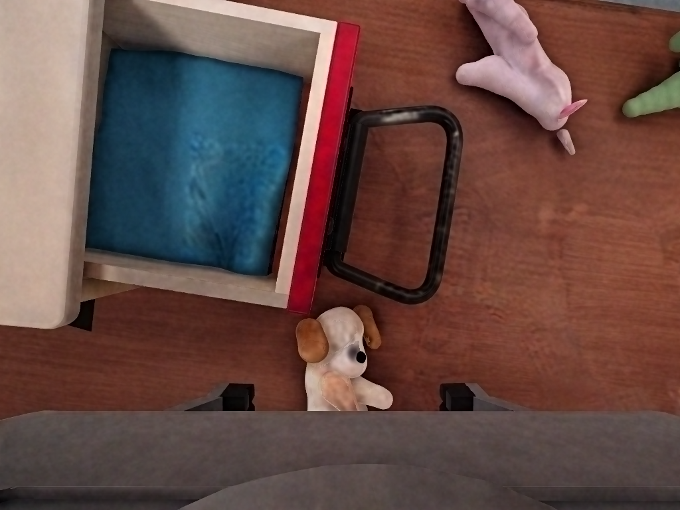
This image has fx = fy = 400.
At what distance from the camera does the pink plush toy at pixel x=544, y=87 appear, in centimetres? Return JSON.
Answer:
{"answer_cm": 22.0}
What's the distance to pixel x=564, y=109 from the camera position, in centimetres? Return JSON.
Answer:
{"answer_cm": 21.2}
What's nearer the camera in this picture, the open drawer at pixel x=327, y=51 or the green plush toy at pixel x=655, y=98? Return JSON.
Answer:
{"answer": "open drawer"}
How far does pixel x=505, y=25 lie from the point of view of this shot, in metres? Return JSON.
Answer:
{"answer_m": 0.214}
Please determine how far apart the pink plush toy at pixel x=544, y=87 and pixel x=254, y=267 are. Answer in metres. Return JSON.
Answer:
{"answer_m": 0.183}
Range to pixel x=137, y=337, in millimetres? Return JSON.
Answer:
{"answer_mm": 236}
